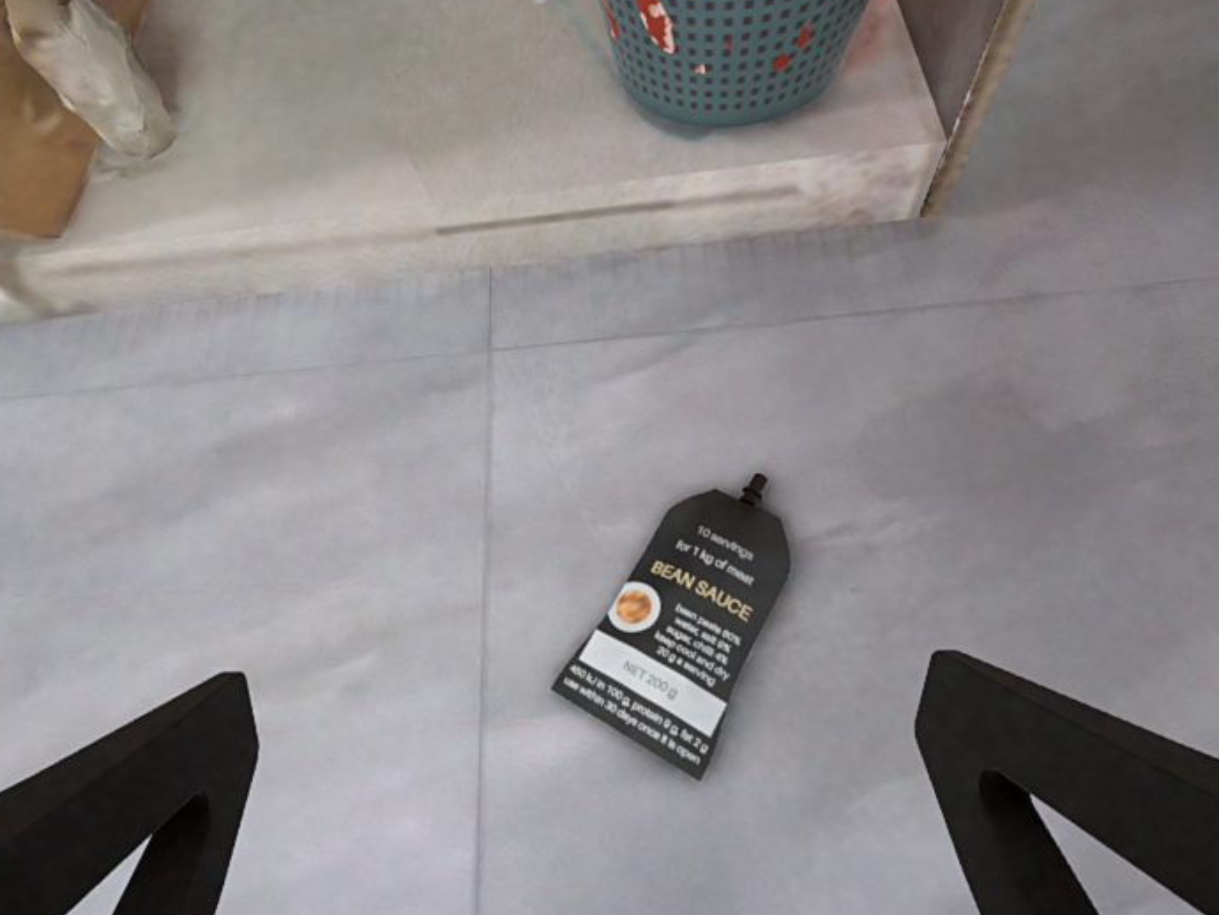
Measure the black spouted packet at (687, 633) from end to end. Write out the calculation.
Physical size ≈ 18.5 cm
Opposite edges: (625, 734), (764, 510)
Size in the image = √((764 − 625)² + (734 − 510)²) = 264 px
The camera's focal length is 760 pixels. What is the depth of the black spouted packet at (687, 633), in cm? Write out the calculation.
Depth = focal length × physical size / size in the image = 760 × 18.5 / 264 = 53.3 cm
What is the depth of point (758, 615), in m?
0.518
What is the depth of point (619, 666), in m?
0.511
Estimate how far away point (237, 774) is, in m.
0.097
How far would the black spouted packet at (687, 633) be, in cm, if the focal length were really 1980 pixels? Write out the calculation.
Depth = focal length × physical size / size in the image = 1980 × 18.5 / 264 = 138.8 cm
